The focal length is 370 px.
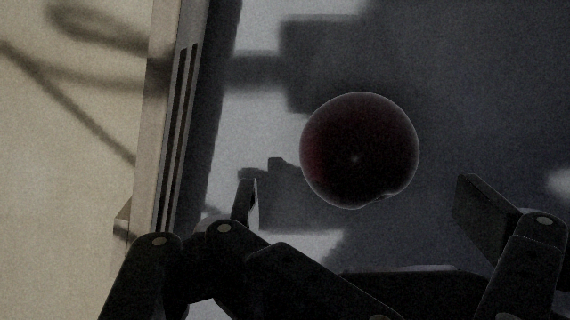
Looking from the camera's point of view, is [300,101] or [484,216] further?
[300,101]

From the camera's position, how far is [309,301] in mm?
80

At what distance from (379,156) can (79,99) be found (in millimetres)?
141

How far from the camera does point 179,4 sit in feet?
0.390

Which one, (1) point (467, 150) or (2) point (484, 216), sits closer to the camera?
(2) point (484, 216)

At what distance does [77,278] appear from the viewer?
219 millimetres

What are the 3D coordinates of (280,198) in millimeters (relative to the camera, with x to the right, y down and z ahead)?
(-3, 21, 208)

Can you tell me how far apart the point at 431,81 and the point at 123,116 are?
15.2cm

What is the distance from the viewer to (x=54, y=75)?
6.85 inches

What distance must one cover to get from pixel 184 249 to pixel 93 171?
0.347ft

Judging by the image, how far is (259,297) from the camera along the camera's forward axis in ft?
0.313

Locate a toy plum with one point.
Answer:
(372, 164)

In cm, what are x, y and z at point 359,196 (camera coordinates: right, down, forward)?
(3.1, 1.5, 15.6)

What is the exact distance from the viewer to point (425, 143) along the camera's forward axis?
0.197 metres

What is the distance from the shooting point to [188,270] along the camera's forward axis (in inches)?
4.30

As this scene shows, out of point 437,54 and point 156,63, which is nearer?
point 156,63

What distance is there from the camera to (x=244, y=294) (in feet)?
0.393

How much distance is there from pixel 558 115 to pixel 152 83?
196 millimetres
